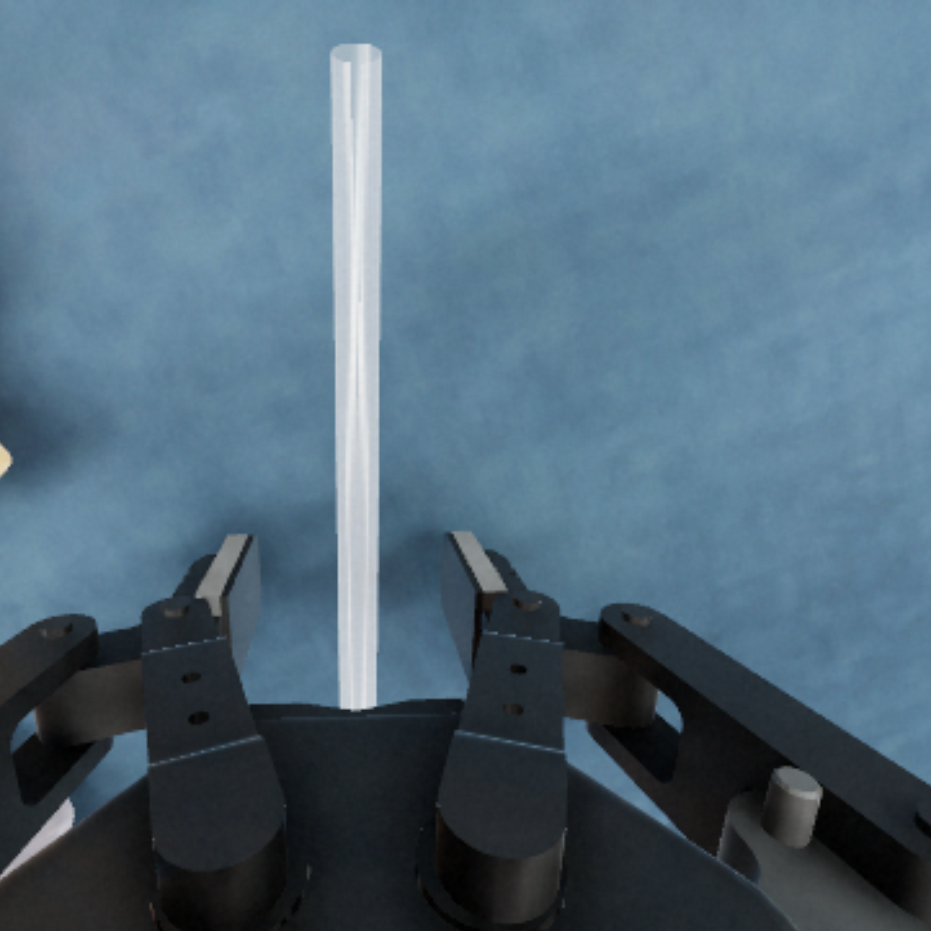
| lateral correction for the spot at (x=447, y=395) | right |
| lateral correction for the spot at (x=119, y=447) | left |
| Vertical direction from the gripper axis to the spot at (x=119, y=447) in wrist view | up |
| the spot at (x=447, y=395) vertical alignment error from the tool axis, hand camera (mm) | up by 43 |
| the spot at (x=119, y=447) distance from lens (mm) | 153 |
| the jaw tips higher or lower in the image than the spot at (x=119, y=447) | lower |
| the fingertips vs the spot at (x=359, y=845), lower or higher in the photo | higher |
